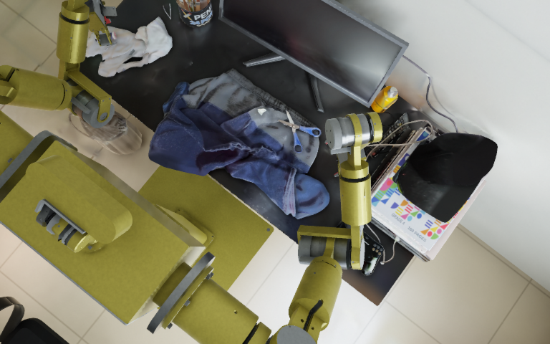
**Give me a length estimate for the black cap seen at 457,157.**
Approximately 0.7 feet.

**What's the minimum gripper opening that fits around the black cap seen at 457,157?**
Approximately 0.5 feet.

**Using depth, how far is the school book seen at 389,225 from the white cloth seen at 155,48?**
Approximately 2.8 feet.

